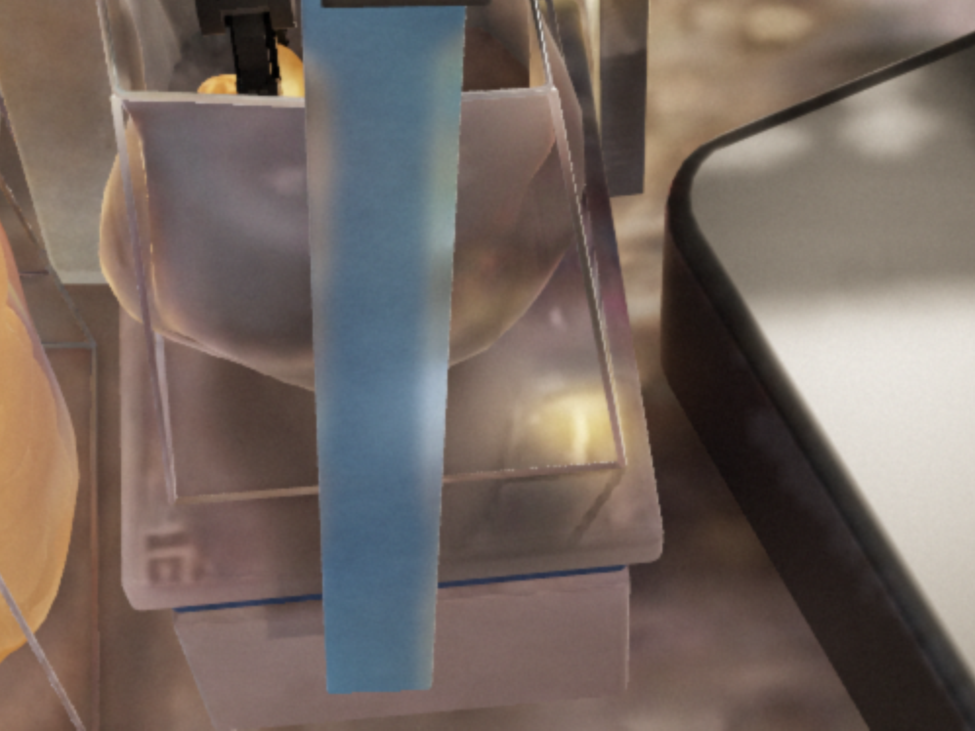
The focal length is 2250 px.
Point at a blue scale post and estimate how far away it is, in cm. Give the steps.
Location: (370, 303)
Opposite edges: (312, 310), (451, 305)
Size in pixels = sqrt((451 - 312)**2 + (310 - 305)**2) = 139 px
Real size ~ 6.9 cm
Depth = focal length * real size / size in pixels = 2250 * 6.9 / 139 = 111.7 cm
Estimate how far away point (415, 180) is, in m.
1.04
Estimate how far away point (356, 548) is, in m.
1.33
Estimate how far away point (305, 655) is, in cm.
161.7
